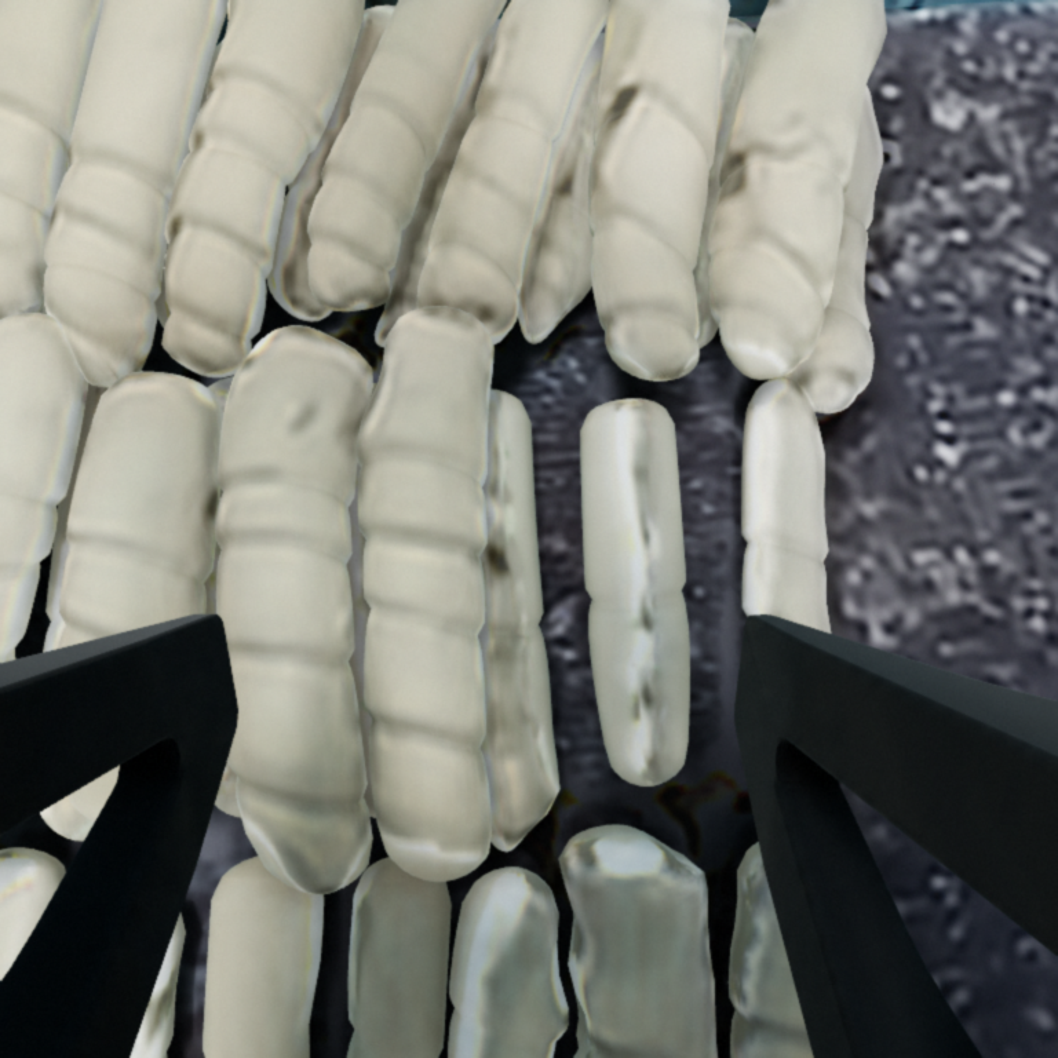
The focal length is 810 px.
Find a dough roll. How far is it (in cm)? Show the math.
Position in the image: (415, 544)
Opposite edges: (422, 880), (426, 307)
Apparent size = sqrt((426 - 422)^2 + (880 - 307)^2) = 573 px
True size ≈ 9.5 cm
Depth = focal length * true size / apparent size = 810 * 9.5 / 573 = 13.4 cm
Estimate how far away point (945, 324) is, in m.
0.18
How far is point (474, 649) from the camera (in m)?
0.13
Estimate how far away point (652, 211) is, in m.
0.15
